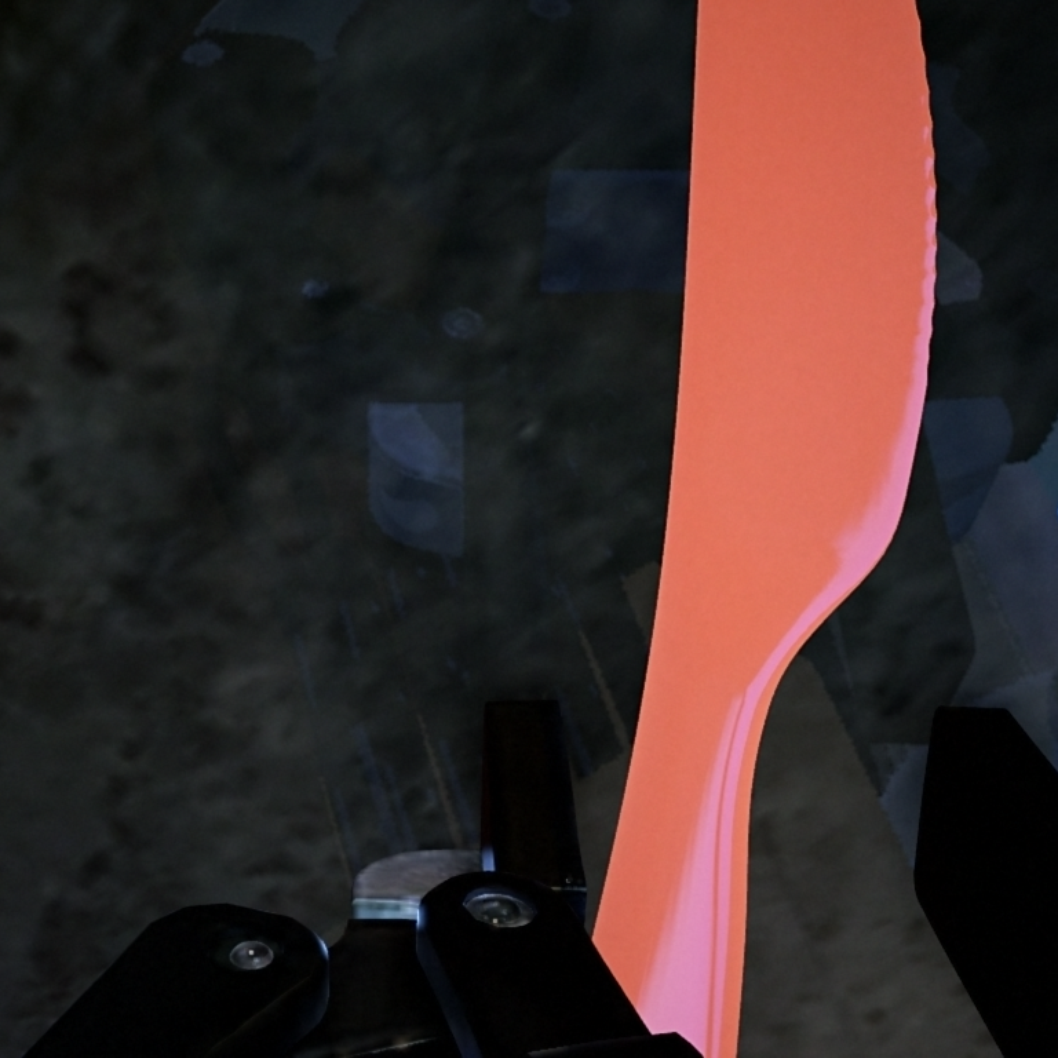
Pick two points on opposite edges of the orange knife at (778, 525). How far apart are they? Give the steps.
Physical size ≈ 2.2 cm
Edge pixels: (668, 513), (892, 538)
Size in the image = √((892 − 668)² + (538 − 513)²) = 225 px
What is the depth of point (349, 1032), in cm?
11.5
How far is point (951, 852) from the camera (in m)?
0.157
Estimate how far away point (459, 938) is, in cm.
11.5
